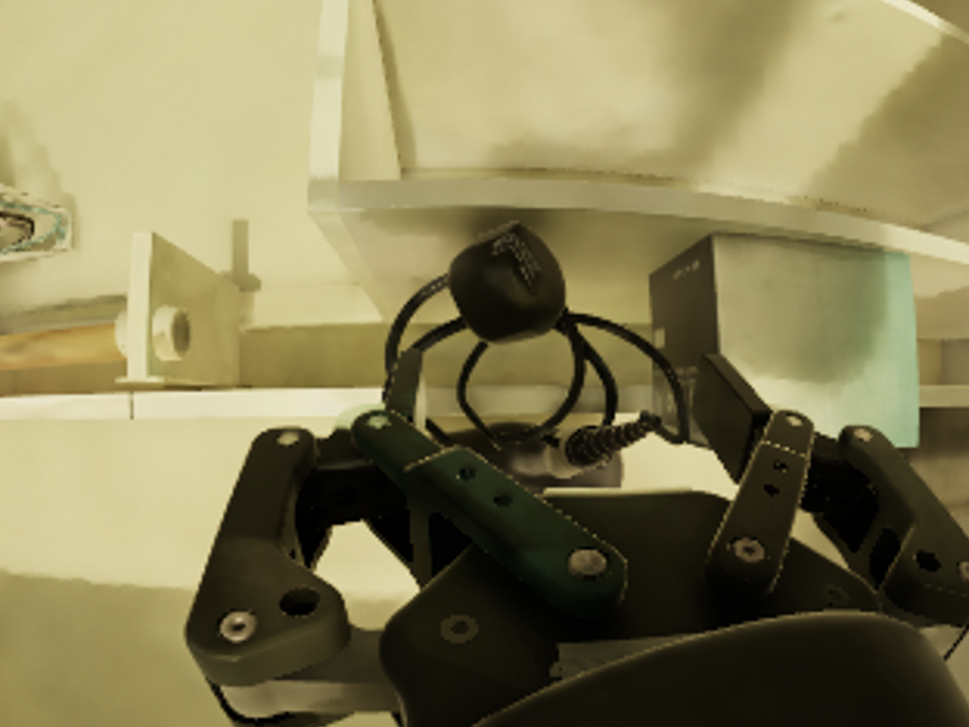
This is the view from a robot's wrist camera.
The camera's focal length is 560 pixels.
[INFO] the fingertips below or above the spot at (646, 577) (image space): above
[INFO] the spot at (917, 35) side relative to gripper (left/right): right
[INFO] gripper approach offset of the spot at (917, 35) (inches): 7.6
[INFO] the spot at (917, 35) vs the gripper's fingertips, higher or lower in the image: higher
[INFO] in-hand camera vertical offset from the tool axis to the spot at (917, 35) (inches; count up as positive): 7.6
